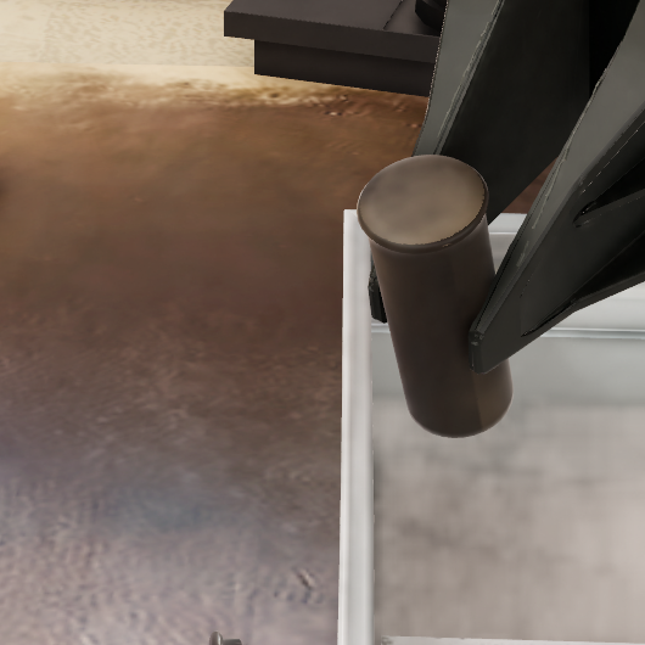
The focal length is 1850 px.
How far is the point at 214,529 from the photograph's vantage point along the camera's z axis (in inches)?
19.42

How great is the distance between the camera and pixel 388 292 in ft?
1.210

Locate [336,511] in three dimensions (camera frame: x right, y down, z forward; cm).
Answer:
(0.4, 5.1, 50.1)

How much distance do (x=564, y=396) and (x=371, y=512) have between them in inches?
5.04

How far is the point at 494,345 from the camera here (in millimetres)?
375

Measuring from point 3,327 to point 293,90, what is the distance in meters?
0.199

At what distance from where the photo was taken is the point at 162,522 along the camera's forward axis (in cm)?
49.6

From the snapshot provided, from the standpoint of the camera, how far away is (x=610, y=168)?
37.5cm

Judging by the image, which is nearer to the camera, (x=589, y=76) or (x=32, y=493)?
(x=589, y=76)

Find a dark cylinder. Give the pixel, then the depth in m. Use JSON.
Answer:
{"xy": [433, 323], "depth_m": 0.369}

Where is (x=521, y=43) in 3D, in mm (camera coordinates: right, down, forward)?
(42, -59, 390)

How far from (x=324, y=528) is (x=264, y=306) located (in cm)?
11.5

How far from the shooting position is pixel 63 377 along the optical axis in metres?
0.554

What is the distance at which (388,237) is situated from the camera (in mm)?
354

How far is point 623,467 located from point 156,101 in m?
0.280

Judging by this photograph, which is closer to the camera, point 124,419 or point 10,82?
point 124,419

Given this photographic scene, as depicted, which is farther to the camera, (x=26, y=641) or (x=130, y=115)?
(x=130, y=115)

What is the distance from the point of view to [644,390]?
55.2cm
